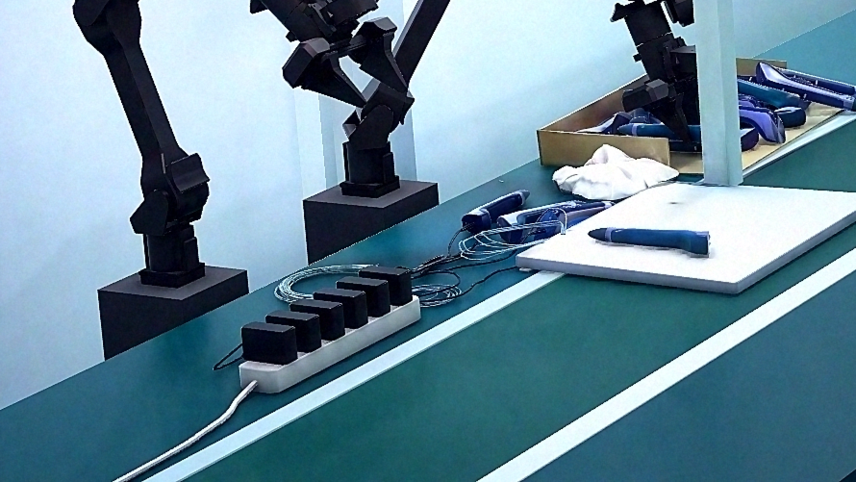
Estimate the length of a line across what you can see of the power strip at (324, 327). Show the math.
Real size ~ 8.0 cm
Endpoints: (311, 299), (340, 359)
Size in the image = sqrt((340 - 311)**2 + (359 - 299)**2) = 67 px
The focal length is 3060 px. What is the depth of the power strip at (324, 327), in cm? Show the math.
Distance from the camera = focal length * real size / size in the image = 3060 * 8.0 / 67 = 365.4 cm
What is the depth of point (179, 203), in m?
3.956
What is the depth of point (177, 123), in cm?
588.4
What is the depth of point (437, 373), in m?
3.554
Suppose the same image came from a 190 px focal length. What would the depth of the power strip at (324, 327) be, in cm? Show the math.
Distance from the camera = focal length * real size / size in the image = 190 * 8.0 / 67 = 22.7 cm
